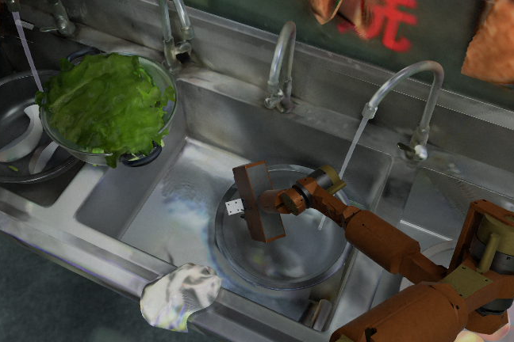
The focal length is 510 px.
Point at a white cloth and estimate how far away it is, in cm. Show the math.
Location: (170, 301)
Opposite edges: (152, 325), (203, 265)
Size in pixels = √((203 - 152)² + (325 - 265)²) = 79 px
Physical size ≈ 13.6 cm
Distance from the camera = focal length × physical size / size in pixels = 510 × 13.6 / 79 = 87.8 cm
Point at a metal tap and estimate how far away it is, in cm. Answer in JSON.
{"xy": [284, 40], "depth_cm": 86.1}
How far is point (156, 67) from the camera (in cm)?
109.5
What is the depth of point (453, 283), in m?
0.541
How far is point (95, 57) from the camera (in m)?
1.093
